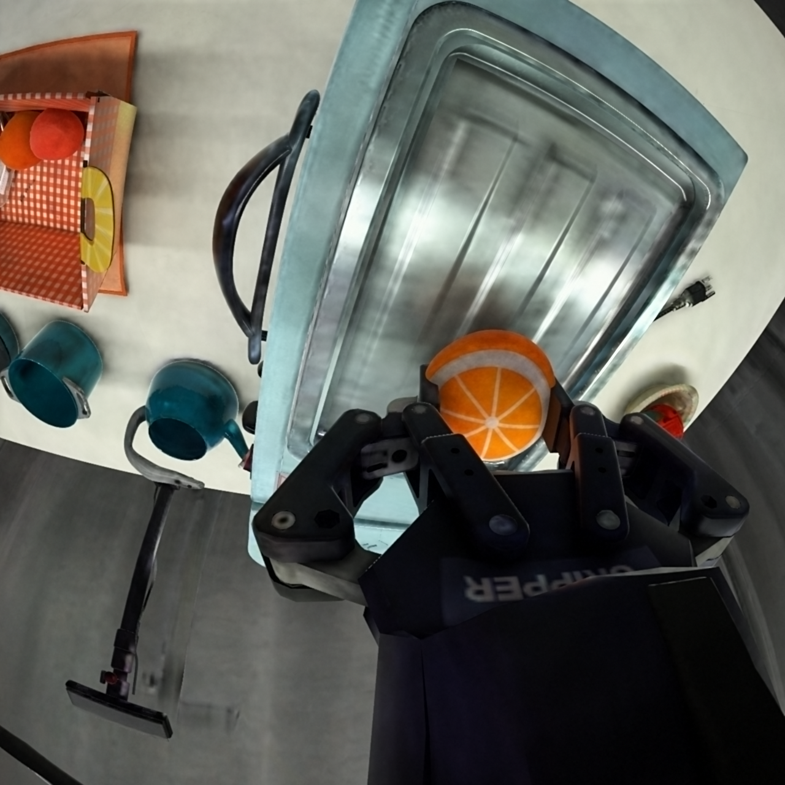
Along the line the hand is pointing, how far ahead of the fingertips does the red toy fruit at 55,140 lie? Tell me briefly.
Still 84 mm.
How much more must the gripper move forward for its fingers to be level with the black power cord? Tell me briefly.
Looks like 243 mm.
up or down in the picture so the gripper points at the red toy fruit at 55,140
Answer in a sentence.
Go up to aim at the red toy fruit at 55,140.
